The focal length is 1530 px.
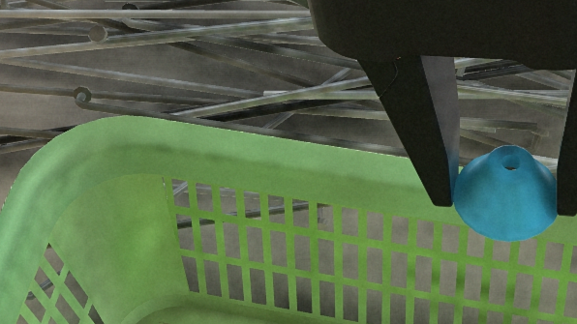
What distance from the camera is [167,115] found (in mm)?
463

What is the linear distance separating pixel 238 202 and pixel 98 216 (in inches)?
1.54

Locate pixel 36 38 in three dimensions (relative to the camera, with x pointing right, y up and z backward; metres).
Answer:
(-0.083, 0.041, -0.505)

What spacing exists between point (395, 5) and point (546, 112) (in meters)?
0.25

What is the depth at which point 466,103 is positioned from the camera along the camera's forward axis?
1.566ft

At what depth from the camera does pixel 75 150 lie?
40.5 centimetres

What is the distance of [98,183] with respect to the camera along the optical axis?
1.348 ft

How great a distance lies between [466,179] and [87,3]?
0.709 ft

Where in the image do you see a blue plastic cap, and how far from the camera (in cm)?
[481,202], 32.3 cm

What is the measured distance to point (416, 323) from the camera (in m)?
0.44

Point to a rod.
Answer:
[97, 37]

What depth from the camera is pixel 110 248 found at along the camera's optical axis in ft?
1.40

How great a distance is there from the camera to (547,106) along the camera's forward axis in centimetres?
45.8

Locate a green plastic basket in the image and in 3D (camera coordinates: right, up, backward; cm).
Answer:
(75, 202), at (-5.7, -1.1, -40.9)

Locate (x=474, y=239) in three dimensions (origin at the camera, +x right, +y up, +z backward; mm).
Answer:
(55, -23, -454)

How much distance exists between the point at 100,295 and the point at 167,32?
0.08 m

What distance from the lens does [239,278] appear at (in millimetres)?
455
